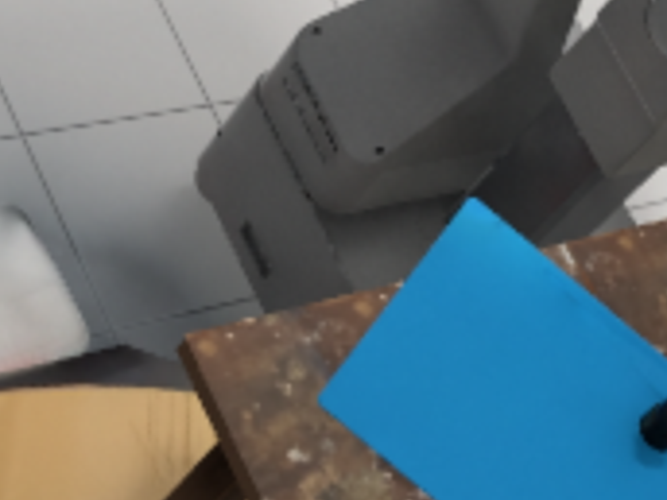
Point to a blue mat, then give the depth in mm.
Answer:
[467,343], 2069 mm

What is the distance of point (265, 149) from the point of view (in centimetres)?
277.7

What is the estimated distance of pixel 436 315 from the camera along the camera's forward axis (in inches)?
81.46

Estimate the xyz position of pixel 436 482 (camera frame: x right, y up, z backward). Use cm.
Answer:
(9.3, -21.0, -196.7)

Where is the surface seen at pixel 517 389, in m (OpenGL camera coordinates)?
(0.175, -0.134, -2.068)

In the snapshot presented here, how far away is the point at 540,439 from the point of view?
2048 millimetres

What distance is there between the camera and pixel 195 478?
2029mm

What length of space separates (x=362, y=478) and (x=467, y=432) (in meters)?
0.129

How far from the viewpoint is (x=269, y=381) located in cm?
194.5

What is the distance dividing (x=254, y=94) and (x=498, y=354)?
2.646 ft

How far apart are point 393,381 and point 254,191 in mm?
848

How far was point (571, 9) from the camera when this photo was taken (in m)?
2.681

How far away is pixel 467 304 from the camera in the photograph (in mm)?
2095

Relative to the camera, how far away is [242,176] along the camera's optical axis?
282.9 centimetres

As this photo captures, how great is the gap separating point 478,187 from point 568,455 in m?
0.748
